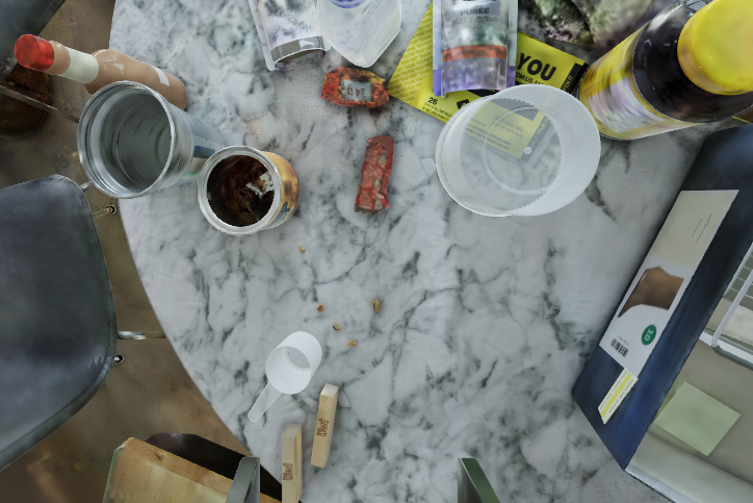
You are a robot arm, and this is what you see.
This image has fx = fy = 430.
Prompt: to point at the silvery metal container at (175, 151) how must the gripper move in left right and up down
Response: Left by 142 mm and up by 144 mm

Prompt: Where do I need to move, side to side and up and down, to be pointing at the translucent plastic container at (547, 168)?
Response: Right by 128 mm and up by 125 mm

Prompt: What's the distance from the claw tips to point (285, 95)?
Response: 368 mm

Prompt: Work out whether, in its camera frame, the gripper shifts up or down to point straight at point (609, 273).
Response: Up

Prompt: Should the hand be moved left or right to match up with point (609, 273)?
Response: Right

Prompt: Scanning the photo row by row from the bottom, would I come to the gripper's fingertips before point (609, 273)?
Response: Yes

